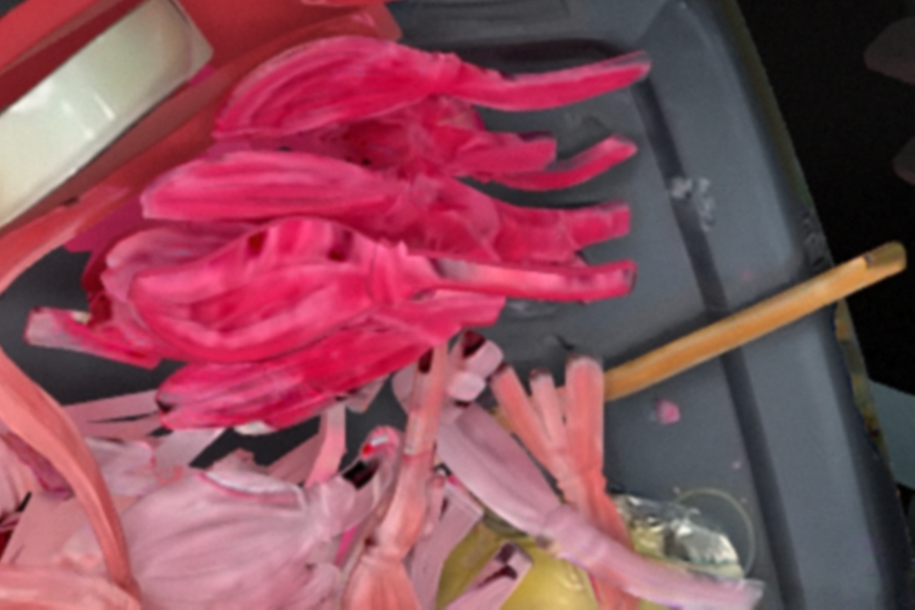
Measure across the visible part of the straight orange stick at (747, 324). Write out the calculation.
Actual size ≈ 9.7 cm
Edges: (603, 390), (906, 252)
Size in pixels = √((906 − 603)² + (390 − 252)²) = 333 px
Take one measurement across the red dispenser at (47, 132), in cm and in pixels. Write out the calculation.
Actual size ≈ 2.4 cm
Edges: (20, 96), (77, 173)
Size in pixels = √((77 − 20)² + (173 − 96)²) = 96 px
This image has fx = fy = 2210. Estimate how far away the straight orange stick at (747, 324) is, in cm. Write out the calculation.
Depth = focal length × actual size / size in pixels = 2210 × 9.7 / 333 = 64.4 cm
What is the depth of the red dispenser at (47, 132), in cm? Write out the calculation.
Depth = focal length × actual size / size in pixels = 2210 × 2.4 / 96 = 55.2 cm
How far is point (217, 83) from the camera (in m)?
0.592
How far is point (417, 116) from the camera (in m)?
0.615
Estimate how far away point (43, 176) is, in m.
0.541
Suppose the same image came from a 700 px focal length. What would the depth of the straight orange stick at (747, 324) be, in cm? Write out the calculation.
Depth = focal length × actual size / size in pixels = 700 × 9.7 / 333 = 20.4 cm
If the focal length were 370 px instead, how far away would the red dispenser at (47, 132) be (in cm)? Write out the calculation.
Depth = focal length × actual size / size in pixels = 370 × 2.4 / 96 = 9.2 cm
